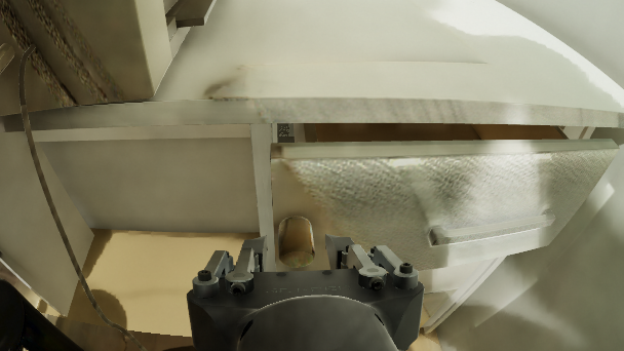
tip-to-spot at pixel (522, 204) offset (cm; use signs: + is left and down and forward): (-21.1, -1.3, 0.8)
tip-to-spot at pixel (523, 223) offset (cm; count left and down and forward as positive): (-21.8, 0.6, 1.0)
